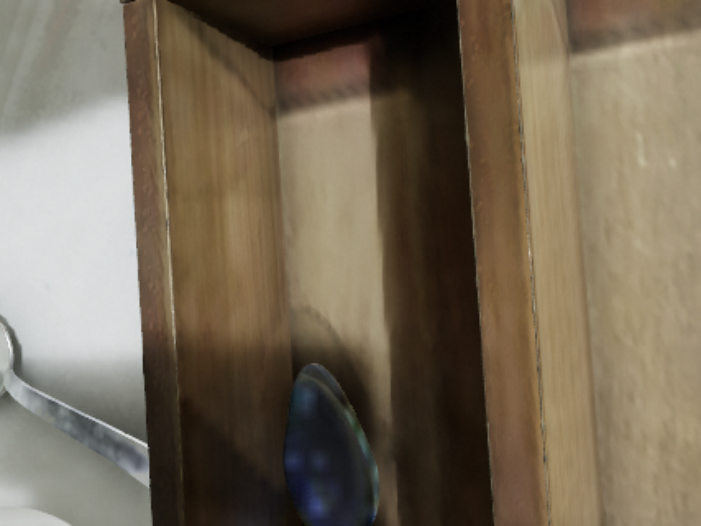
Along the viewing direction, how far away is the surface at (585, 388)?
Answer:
~145 millimetres
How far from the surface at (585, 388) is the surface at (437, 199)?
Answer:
~50 millimetres
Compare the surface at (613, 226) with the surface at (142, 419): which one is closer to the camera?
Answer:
The surface at (613, 226)
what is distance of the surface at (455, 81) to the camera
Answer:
~167 millimetres
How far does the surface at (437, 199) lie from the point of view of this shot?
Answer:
~169 millimetres
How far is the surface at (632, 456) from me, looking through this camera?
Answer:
~151 millimetres
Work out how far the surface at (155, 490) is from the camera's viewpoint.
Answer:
~151 millimetres
